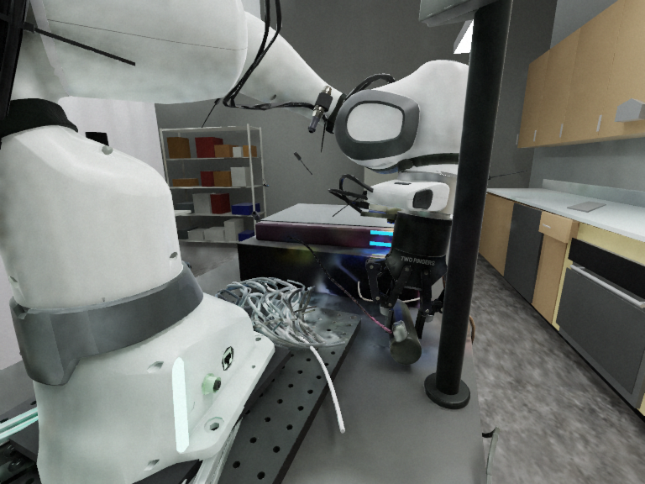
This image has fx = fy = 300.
the point at (596, 449) depth from viewpoint (cm): 131.2
depth of the dark olive-green cylinder at (407, 334) (cm): 39.1
closer to viewer the point at (620, 265) vs the point at (336, 307): point at (336, 307)
camera-to-point at (249, 413) distance (cm): 31.4
closer to camera (the point at (372, 215) vs the point at (543, 483)): point at (372, 215)
Euclidean distance the dark olive-green cylinder at (407, 334) to the point at (620, 265) (cm): 176.3
3D dist the point at (543, 483) to the point at (249, 413) (cm): 150.2
the point at (233, 300) distance from lens (cm): 56.7
